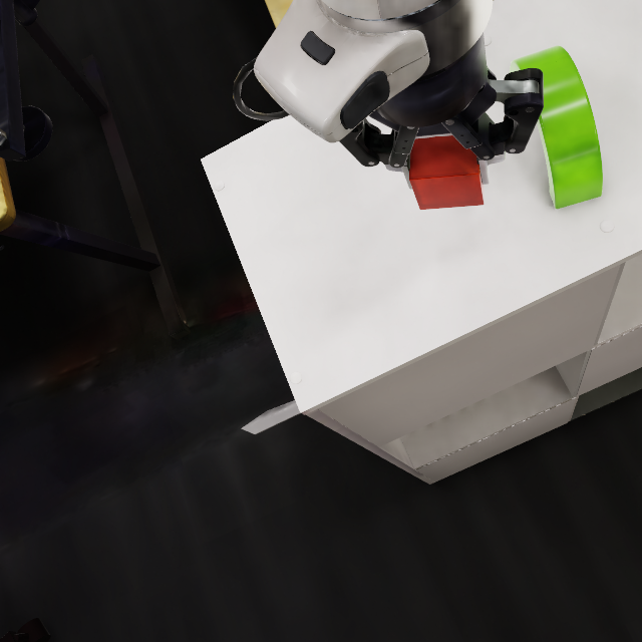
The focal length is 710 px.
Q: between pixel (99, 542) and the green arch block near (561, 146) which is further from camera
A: pixel (99, 542)
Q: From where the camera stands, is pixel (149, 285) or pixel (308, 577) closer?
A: pixel (308, 577)
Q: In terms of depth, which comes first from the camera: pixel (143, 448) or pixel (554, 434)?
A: pixel (554, 434)
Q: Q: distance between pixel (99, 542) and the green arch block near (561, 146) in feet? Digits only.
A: 4.7
